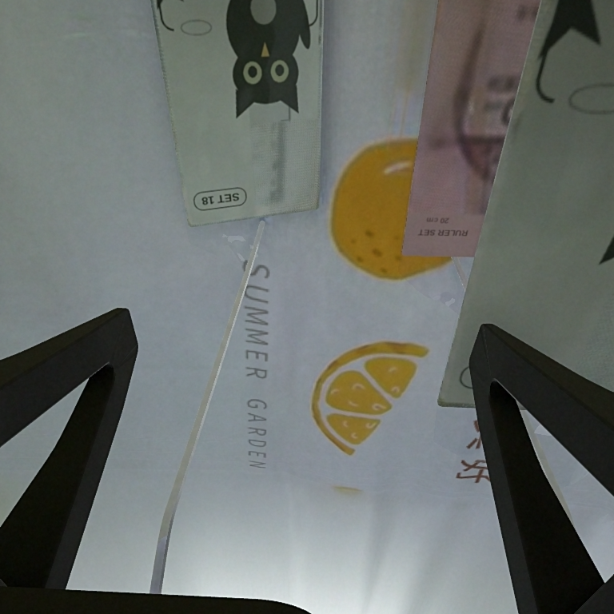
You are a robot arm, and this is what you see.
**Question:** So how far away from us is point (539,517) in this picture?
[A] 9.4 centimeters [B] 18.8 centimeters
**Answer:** [A]

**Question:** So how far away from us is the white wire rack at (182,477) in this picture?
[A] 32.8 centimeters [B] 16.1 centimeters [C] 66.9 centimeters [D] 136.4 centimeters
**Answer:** [B]

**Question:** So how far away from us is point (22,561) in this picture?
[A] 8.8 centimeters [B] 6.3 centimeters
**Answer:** [A]

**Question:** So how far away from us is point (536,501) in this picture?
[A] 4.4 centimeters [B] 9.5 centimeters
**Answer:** [B]

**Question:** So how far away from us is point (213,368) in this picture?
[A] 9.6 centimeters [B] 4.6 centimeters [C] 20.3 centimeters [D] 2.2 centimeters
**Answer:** [C]

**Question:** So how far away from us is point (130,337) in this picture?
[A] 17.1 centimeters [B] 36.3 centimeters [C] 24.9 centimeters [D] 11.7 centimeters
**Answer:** [D]

